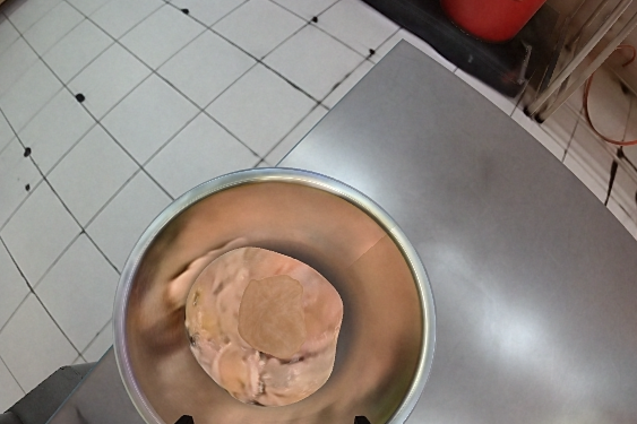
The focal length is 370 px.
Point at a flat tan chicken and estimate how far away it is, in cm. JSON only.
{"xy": [266, 311], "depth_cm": 21.2}
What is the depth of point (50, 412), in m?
0.715
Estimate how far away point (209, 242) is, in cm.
23.7
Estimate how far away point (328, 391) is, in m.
0.229
